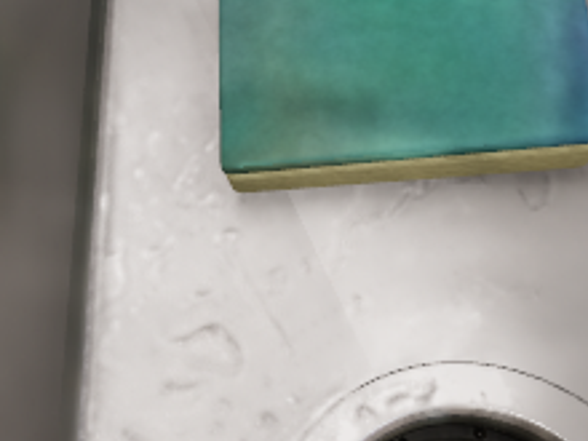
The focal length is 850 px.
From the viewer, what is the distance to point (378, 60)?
258 mm

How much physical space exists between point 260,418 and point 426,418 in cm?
4.9

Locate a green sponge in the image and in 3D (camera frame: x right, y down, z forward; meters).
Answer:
(298,65), at (0.001, -0.048, 0.261)

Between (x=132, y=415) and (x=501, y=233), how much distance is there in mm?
125

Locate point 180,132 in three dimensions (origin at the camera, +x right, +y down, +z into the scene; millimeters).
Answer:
(-39, -30, 285)

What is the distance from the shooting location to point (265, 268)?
27.1cm

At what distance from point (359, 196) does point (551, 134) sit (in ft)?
0.200

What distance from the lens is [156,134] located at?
28.5 centimetres

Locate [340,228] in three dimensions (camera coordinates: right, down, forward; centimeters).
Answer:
(1.4, 0.2, 27.3)

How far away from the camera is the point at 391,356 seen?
0.261 m

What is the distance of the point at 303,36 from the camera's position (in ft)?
0.864

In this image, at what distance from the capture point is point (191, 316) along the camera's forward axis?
0.872 ft

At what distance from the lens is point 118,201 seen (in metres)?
0.277

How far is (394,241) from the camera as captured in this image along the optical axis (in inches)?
10.65
